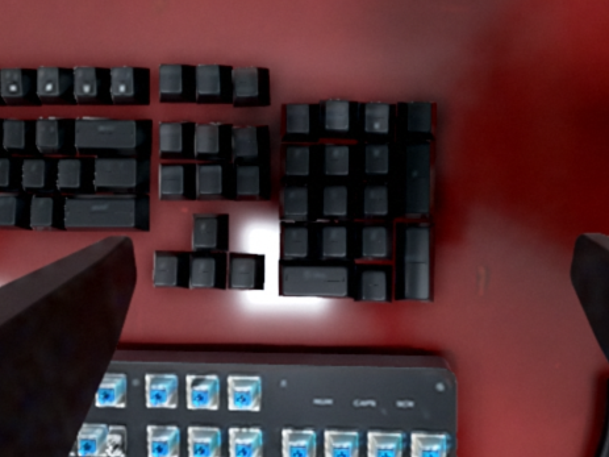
Operator: How far must the end effector travel sideways and vertically to aim directly at the spot at (599, 423)?
Robot: Right 12.4 centimetres and down 14.4 centimetres
Operator: Tell me the distance from the viewpoint to the black keycap at (291, 203).
Robot: 25.7 centimetres
Operator: How far should the end effector advance along its axis to be level with the spot at (599, 423)?
Robot: 10.3 centimetres
Operator: For alignment with the black keycap at (291, 203), is a left correction of the hand required?
Robot: Yes
